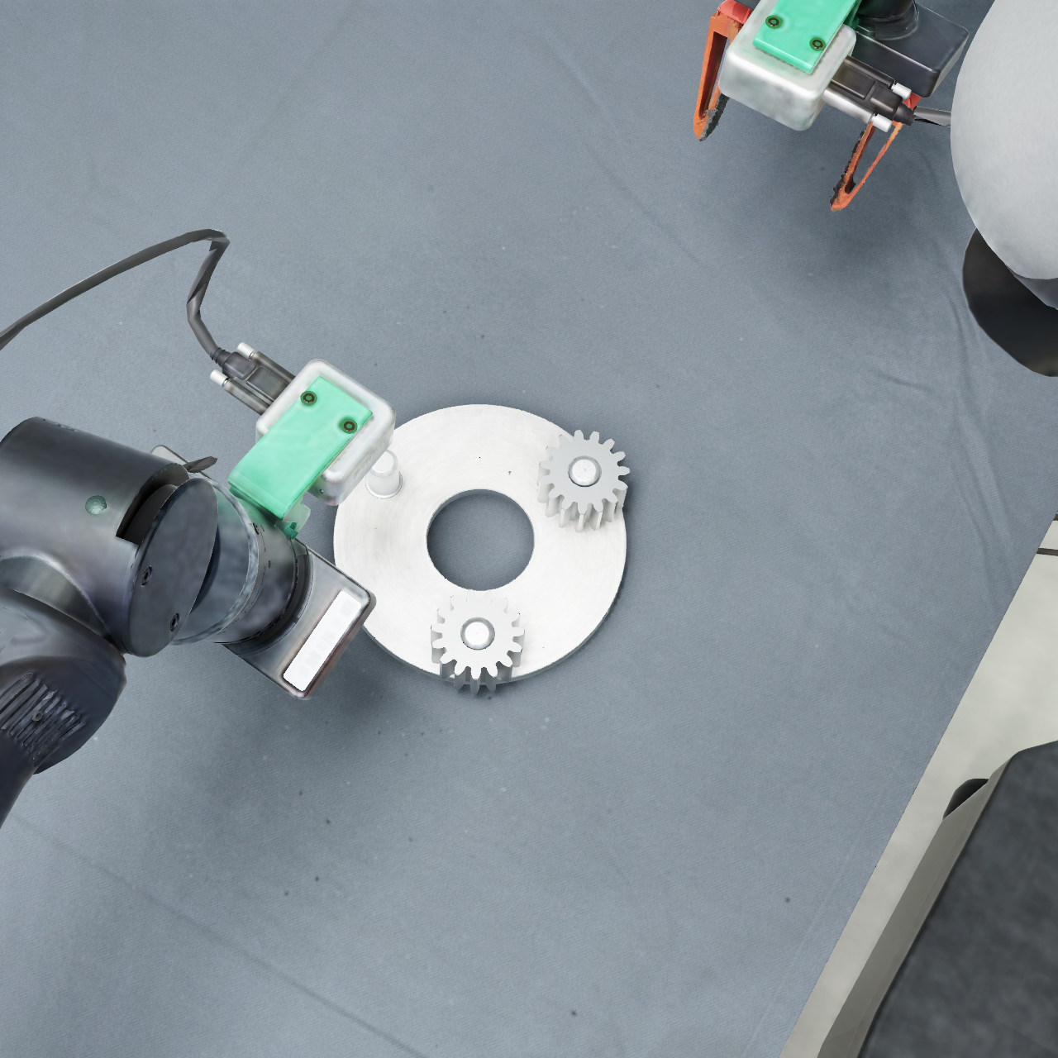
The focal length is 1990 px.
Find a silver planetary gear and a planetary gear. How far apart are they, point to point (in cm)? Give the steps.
Silver planetary gear: at (501, 650), depth ≈ 88.6 cm
Planetary gear: at (575, 498), depth ≈ 91.2 cm
Offset in the image plane ≈ 7.7 cm
Depth offset = 91.2 - 88.6 = 2.6 cm
Total distance = sqrt(offset in the image plane^2 + depth offset^2) = sqrt(7.7^2 + 2.6^2) = 8.1 cm
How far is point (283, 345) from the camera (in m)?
0.968
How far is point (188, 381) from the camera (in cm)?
95.9
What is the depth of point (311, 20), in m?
1.031
